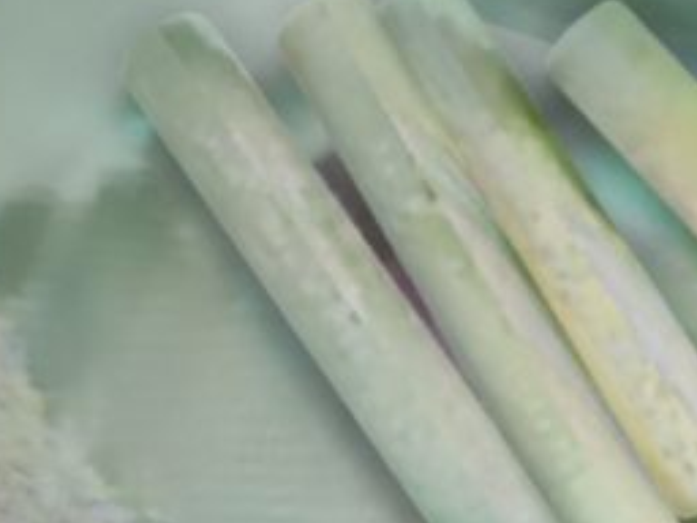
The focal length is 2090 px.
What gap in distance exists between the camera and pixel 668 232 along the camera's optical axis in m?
0.476

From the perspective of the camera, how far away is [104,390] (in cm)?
46.6

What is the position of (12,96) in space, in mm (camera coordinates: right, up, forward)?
(-77, 38, 482)

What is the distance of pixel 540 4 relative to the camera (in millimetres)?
488

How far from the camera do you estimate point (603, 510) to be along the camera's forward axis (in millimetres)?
436

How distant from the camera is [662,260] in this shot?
47.5 centimetres

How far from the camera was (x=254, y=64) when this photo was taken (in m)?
0.484

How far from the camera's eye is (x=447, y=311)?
45.0 cm

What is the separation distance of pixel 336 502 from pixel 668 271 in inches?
3.62

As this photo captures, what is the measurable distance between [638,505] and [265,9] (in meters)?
0.145

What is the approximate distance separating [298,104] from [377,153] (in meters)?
0.035

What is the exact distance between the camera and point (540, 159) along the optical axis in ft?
1.491

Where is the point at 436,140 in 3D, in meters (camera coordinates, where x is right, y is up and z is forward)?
(0.019, 0.026, 0.456)

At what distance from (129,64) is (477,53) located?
77 millimetres
